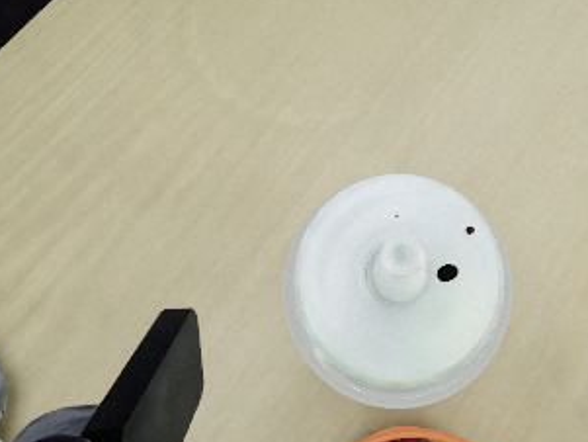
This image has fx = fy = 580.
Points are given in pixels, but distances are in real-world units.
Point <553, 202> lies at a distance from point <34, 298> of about 23.5 centimetres.
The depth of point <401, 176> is 11.2 centimetres.
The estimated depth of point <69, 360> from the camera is 27.5 centimetres.
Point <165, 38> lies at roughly 30.2 centimetres from the camera.
